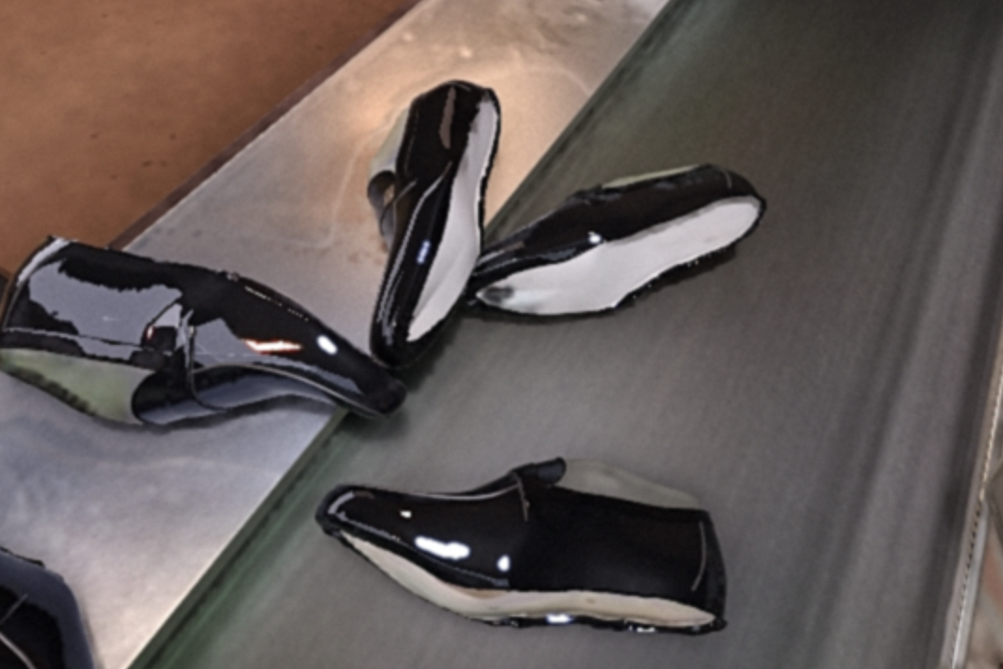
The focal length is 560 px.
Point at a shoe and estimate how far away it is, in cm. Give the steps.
Pixel: (572, 563)
Edge pixels: (331, 536), (721, 549)
Size in pixels = sqrt((721 - 331)^2 + (549 - 536)^2) = 390 px
Physical size ≈ 25.6 cm
Depth = focal length * physical size / size in pixels = 560 * 25.6 / 390 = 36.8 cm
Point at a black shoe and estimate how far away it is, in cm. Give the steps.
Pixel: (529, 272)
Edge pixels: (482, 312), (736, 174)
Size in pixels = sqrt((736 - 482)^2 + (312 - 174)^2) = 289 px
Physical size ≈ 24.7 cm
Depth = focal length * physical size / size in pixels = 560 * 24.7 / 289 = 47.9 cm
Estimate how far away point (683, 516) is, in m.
0.395
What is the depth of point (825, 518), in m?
0.453
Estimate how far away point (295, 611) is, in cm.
37.9
